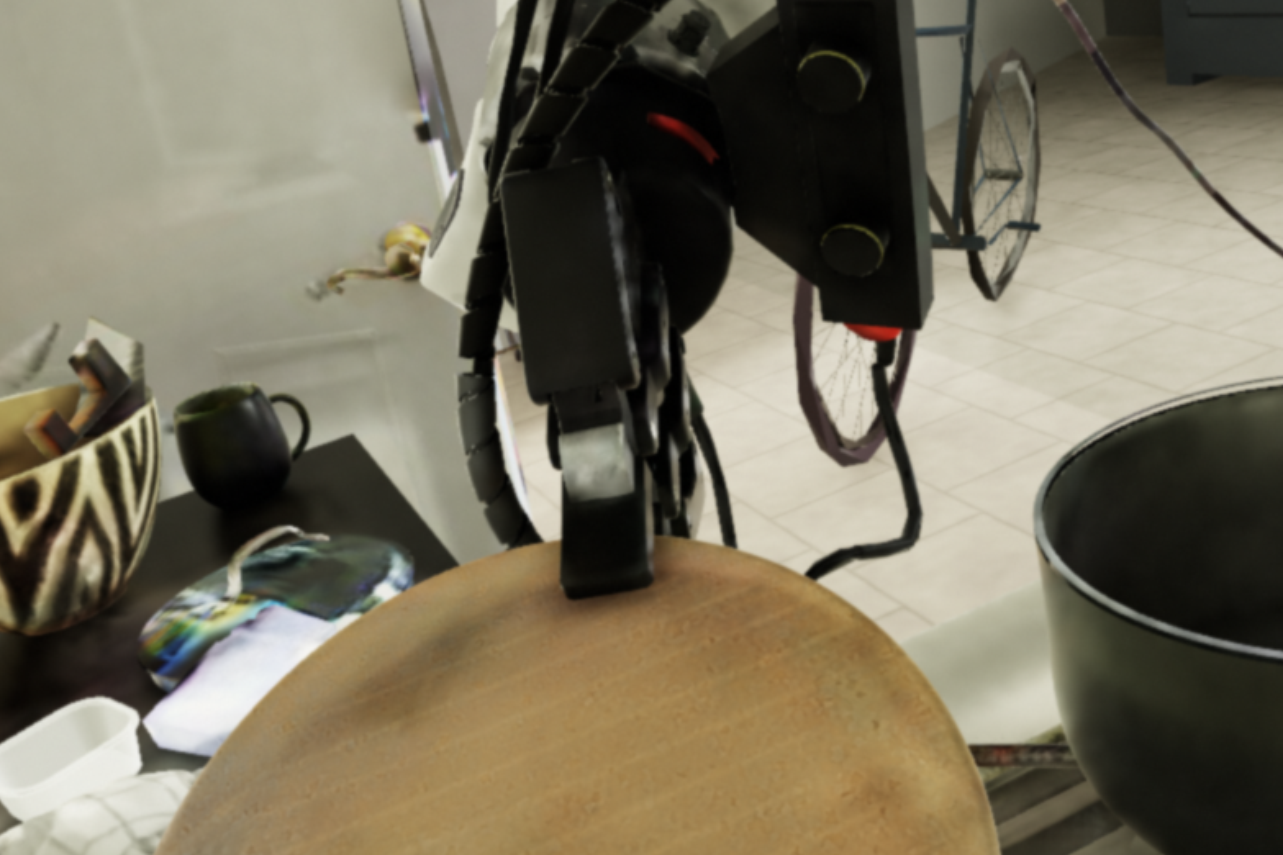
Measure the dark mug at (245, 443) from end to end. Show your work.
Physical span ≈ 13.4 cm
Opposite edges: (181, 460), (311, 427)
Span in the image = √((311 − 181)² + (460 − 427)²) = 134 px
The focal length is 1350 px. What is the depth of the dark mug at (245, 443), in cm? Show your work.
Distance = focal length × physical span / span in the image = 1350 × 13.4 / 134 = 135.0 cm
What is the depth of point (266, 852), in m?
0.286
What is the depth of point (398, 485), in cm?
165.4
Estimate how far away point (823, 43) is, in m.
0.392
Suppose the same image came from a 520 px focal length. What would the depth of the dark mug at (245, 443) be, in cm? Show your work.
Distance = focal length × physical span / span in the image = 520 × 13.4 / 134 = 52.0 cm
